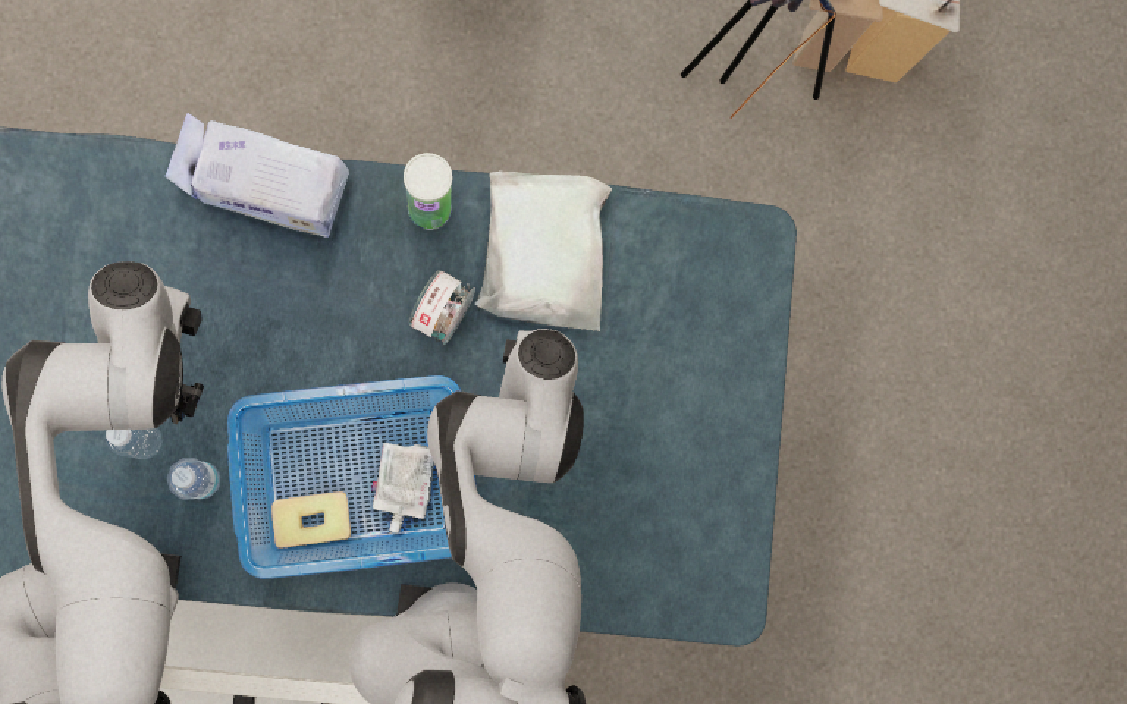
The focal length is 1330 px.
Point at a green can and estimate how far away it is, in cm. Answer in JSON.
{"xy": [424, 211], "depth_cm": 195.9}
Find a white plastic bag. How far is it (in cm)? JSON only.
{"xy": [540, 288], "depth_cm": 204.8}
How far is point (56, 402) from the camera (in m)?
1.409
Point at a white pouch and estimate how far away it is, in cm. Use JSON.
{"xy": [398, 492], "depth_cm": 199.5}
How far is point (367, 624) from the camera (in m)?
2.541
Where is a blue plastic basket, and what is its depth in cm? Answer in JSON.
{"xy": [257, 558], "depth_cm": 191.5}
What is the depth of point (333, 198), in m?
2.016
